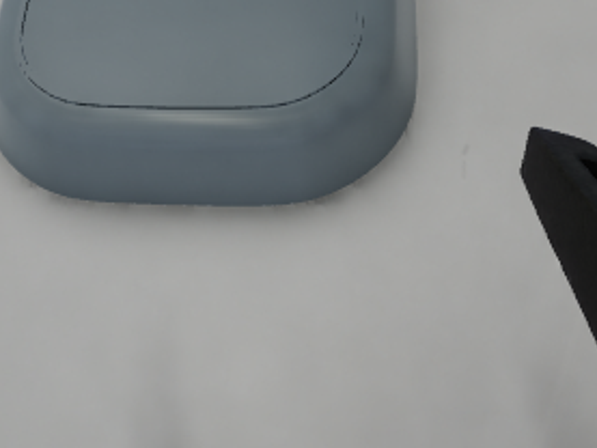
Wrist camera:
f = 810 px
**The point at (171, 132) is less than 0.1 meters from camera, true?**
No.

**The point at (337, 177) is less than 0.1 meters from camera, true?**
No.

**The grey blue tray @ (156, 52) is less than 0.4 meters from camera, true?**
Yes.

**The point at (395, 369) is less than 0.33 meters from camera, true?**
Yes.

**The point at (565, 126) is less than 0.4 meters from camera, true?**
Yes.

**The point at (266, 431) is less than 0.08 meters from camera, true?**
No.

